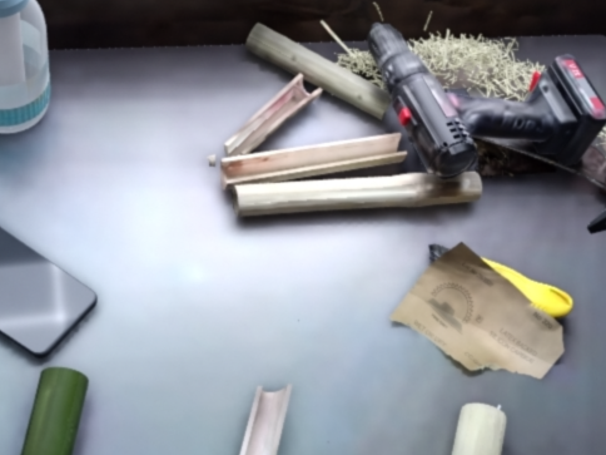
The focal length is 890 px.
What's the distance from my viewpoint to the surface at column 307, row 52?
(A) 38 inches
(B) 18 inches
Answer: A
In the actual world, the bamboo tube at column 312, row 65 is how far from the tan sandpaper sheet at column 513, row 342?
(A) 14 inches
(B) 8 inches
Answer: A
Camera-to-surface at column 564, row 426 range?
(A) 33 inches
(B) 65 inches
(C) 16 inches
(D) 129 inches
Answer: A
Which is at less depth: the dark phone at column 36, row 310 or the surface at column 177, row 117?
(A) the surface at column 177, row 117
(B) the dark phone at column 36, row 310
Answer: B
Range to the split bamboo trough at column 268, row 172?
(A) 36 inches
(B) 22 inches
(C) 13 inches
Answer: A
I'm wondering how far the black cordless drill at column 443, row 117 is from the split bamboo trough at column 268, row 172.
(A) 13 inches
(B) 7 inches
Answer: B
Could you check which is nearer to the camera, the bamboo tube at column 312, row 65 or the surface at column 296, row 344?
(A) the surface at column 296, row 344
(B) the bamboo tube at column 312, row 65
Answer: A
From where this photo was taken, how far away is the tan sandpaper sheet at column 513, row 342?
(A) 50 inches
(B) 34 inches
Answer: B
